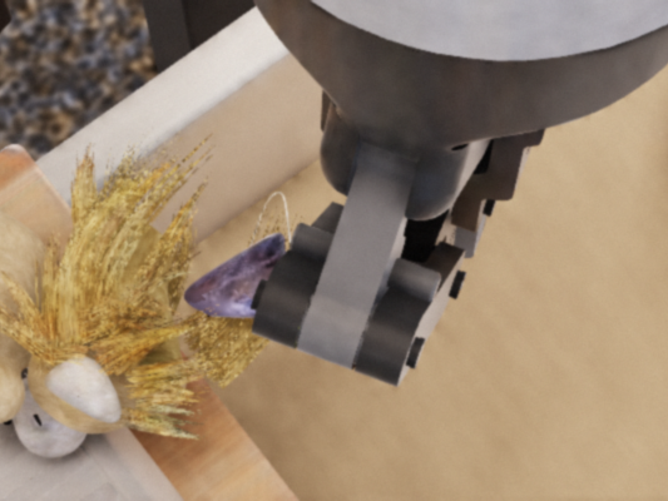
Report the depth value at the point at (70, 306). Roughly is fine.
~56 cm.
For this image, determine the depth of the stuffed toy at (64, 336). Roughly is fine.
~56 cm.
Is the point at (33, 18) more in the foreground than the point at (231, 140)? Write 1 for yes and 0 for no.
0
